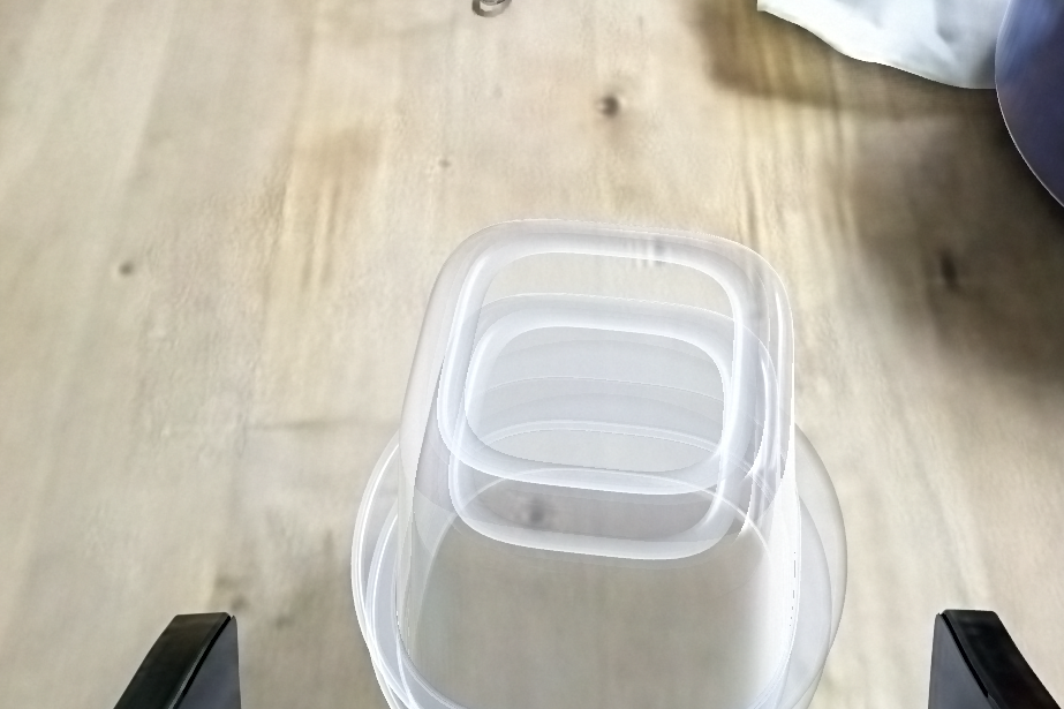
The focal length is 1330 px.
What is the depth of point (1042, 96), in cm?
26.8
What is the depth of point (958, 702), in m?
0.152
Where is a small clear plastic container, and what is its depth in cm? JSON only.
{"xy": [625, 364], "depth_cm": 16.3}
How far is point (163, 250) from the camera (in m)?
0.280
